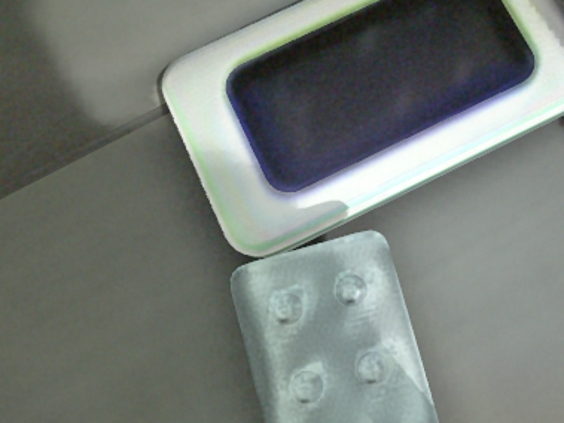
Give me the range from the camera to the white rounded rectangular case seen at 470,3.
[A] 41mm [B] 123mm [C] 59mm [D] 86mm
B
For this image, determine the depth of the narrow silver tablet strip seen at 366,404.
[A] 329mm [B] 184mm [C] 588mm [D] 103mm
D
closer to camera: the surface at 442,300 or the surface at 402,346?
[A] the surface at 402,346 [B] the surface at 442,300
A
